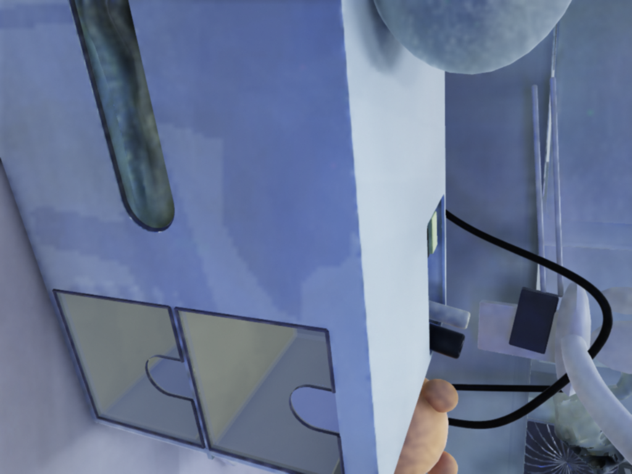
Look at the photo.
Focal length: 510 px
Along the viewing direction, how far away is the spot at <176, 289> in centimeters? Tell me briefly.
About 15.0 cm from the camera.
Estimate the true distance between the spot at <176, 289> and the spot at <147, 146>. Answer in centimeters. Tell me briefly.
4.2 cm or so.
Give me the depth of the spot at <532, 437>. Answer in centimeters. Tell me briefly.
Approximately 66.0 cm.
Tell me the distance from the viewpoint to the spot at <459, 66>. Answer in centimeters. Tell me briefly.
Depth: 11.6 cm.
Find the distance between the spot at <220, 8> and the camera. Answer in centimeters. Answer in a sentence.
The camera is 11.0 cm from the spot at <220, 8>.
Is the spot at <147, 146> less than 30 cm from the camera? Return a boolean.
True
